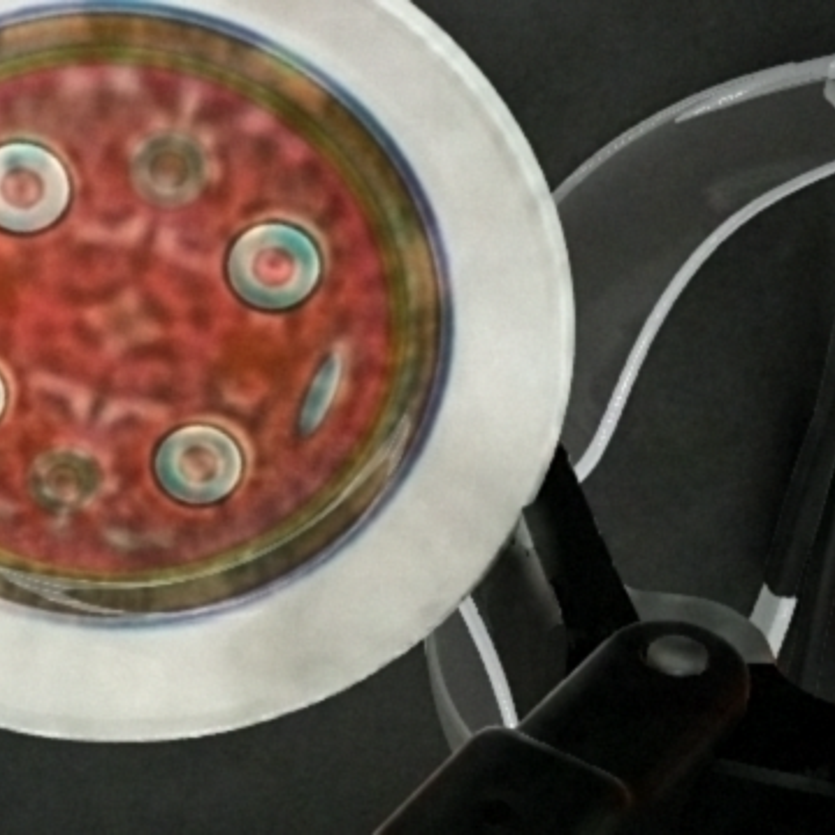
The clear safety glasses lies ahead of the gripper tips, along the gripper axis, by 1.6 inches.
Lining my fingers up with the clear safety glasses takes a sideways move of 3.1 inches right.
